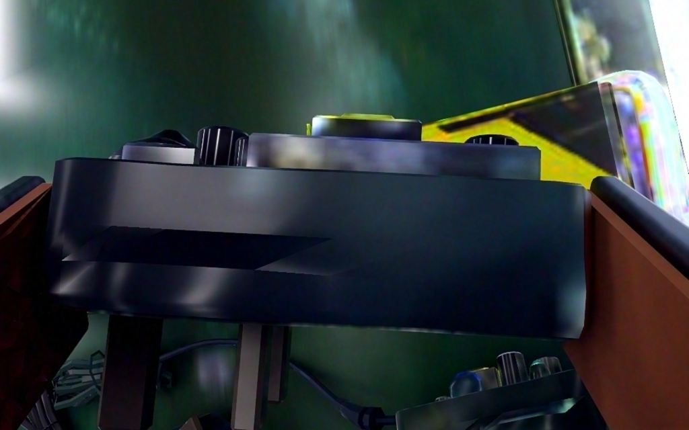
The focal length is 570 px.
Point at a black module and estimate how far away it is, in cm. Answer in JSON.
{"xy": [304, 246], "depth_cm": 6.9}
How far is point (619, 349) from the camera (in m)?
0.070
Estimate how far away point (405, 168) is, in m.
0.078
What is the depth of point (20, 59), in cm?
41.2
